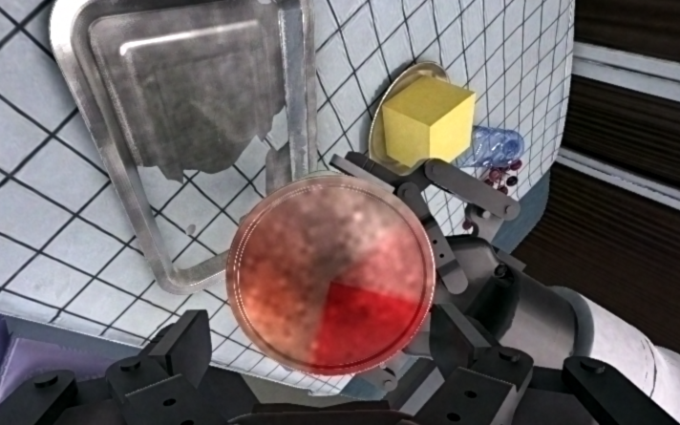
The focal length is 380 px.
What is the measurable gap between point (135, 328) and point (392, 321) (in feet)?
1.063

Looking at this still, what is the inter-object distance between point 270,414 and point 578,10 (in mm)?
809

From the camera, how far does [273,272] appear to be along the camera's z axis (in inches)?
4.76

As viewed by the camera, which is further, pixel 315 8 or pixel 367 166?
pixel 315 8

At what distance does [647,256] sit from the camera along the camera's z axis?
3.639ft

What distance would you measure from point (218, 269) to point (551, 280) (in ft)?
4.496

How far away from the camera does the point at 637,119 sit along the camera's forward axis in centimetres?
82.6

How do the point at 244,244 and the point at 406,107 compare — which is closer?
the point at 244,244

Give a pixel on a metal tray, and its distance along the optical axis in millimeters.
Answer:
[162,31], 270 millimeters

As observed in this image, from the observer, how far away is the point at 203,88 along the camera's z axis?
30.4 centimetres

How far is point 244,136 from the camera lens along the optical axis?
0.345 meters

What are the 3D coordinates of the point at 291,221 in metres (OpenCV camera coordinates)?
(-0.016, 0.004, 0.120)

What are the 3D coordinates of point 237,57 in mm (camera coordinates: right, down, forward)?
(-82, -115, 312)

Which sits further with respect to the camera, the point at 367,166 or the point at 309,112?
the point at 309,112

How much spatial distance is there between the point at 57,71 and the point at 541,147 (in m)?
0.821

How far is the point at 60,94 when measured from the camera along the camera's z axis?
0.244 metres

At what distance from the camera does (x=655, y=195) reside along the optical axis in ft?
3.251

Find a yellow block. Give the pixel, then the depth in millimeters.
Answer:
[447, 124], 420 millimeters

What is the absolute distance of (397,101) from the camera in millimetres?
441
